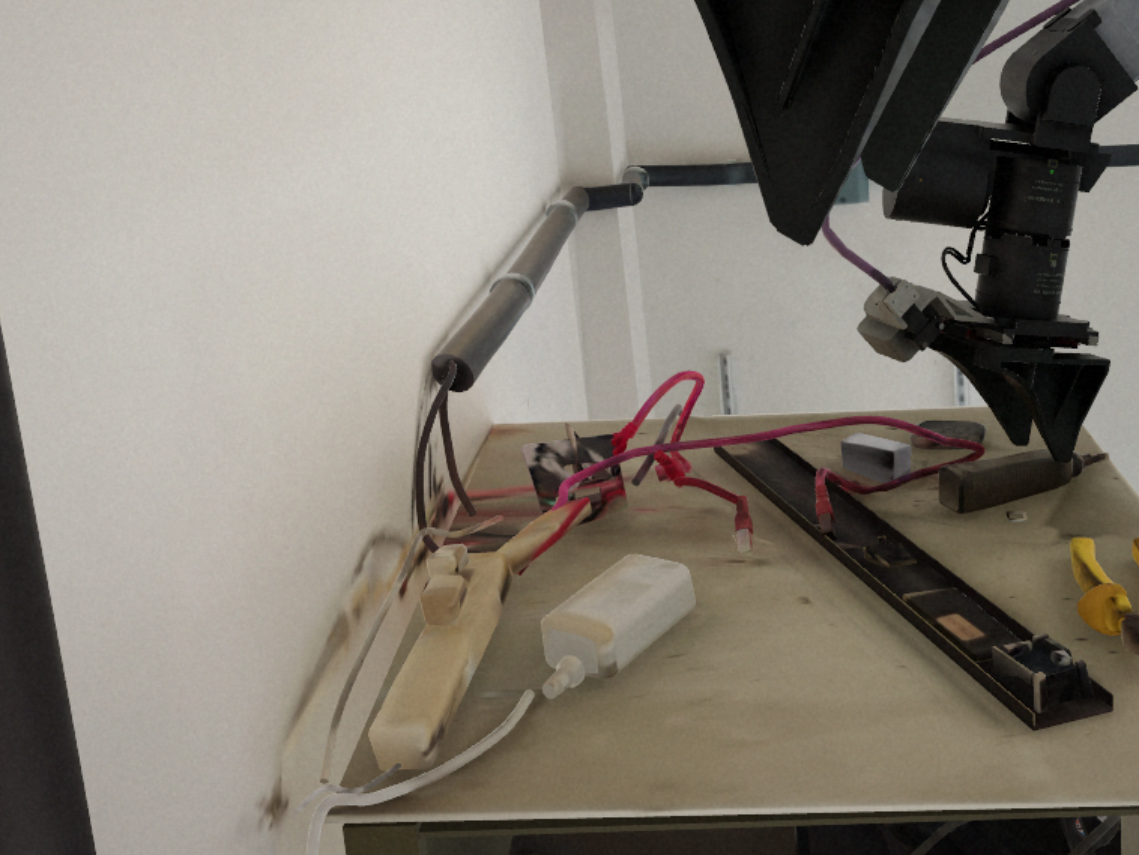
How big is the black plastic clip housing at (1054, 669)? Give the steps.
Physical span ≈ 4.3 cm
Opposite edges: (1003, 683), (1084, 661)
Apparent span = √((1084 − 1003)² + (683 − 661)²) = 84 px
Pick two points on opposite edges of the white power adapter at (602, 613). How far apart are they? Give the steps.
Physical span ≈ 5.1 cm
Opposite edges: (582, 587), (635, 657)
Apparent span = √((635 − 582)² + (657 − 587)²) = 88 px
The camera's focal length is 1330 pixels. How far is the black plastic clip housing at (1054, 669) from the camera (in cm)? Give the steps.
Depth = focal length × physical span / apparent span = 1330 × 4.3 / 84 = 68.1 cm
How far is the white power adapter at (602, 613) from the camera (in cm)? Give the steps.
Depth = focal length × physical span / apparent span = 1330 × 5.1 / 88 = 77.1 cm
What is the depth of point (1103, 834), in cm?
70.1
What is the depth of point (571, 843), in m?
1.002
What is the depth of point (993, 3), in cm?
41.5
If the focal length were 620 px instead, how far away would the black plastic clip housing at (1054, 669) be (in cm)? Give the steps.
Depth = focal length × physical span / apparent span = 620 × 4.3 / 84 = 31.7 cm
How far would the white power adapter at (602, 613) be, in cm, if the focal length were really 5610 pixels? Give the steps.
Depth = focal length × physical span / apparent span = 5610 × 5.1 / 88 = 325.1 cm
